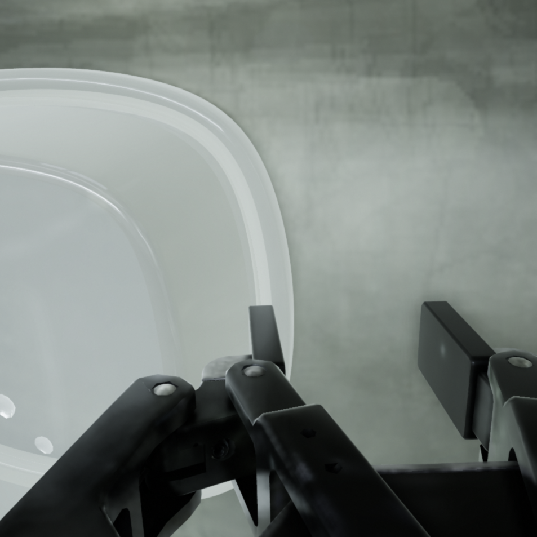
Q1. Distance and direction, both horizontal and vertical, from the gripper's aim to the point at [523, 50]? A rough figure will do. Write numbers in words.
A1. five centimetres right / eight centimetres up

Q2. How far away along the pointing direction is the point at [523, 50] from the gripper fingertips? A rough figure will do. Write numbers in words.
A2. one centimetre

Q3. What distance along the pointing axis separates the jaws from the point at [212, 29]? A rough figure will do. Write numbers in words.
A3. four centimetres

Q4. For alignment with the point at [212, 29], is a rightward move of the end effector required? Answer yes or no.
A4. no

